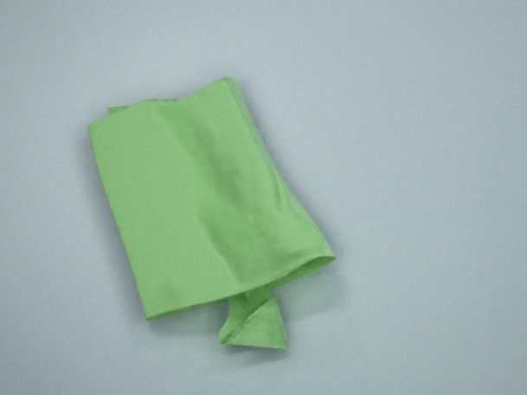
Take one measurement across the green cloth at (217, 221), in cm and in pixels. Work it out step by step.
True size: about 7.3 cm
Edges: (125, 251), (295, 196)
Apparent size = sqrt((295 - 125)^2 + (251 - 196)^2) = 179 px
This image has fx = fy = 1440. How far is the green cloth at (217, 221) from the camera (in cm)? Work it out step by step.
Depth = focal length * true size / apparent size = 1440 * 7.3 / 179 = 58.7 cm
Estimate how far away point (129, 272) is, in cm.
58.8
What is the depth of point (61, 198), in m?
0.60
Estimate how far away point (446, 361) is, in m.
0.58
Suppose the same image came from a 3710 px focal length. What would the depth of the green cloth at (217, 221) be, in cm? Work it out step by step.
Depth = focal length * true size / apparent size = 3710 * 7.3 / 179 = 151.3 cm
